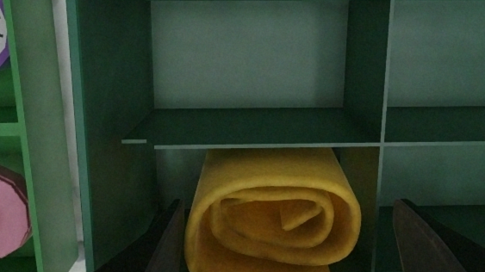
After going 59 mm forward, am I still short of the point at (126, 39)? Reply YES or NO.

NO

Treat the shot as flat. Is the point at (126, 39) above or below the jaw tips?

above

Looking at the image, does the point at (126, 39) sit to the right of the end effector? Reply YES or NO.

NO

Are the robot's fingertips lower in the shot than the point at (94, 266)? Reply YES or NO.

NO

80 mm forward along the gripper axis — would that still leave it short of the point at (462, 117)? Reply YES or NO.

NO

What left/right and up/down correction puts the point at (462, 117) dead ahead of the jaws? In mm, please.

right: 92 mm / up: 41 mm

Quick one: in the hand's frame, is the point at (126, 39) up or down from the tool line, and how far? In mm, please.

up: 80 mm

